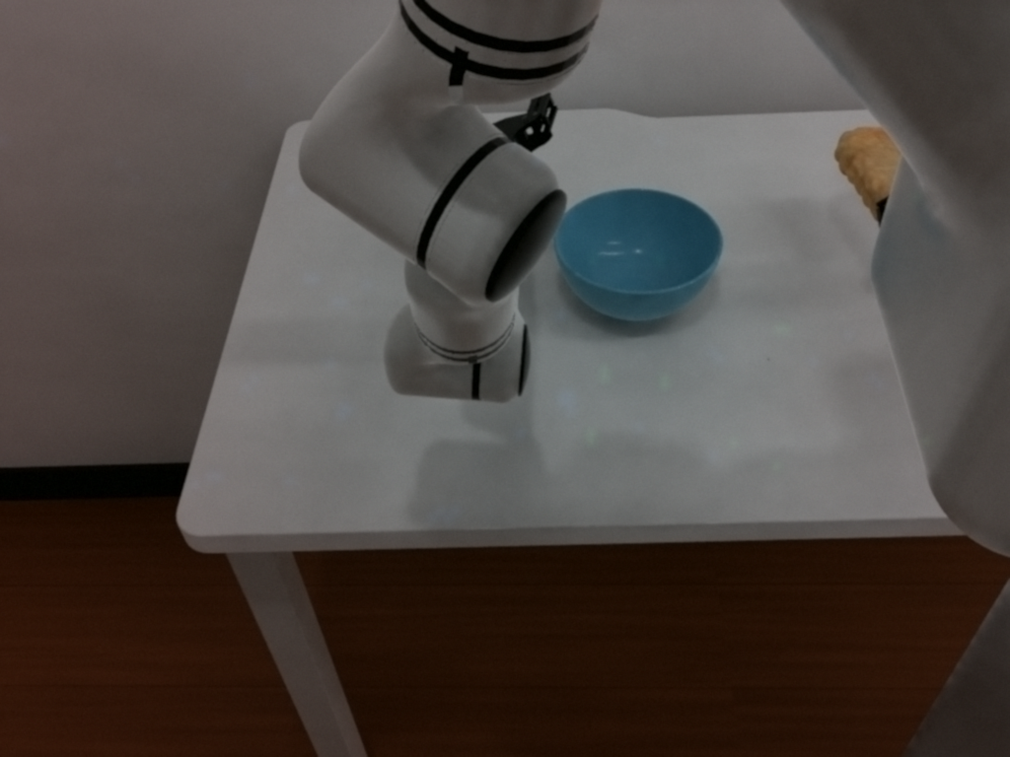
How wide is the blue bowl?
148 mm

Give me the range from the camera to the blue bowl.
936 mm

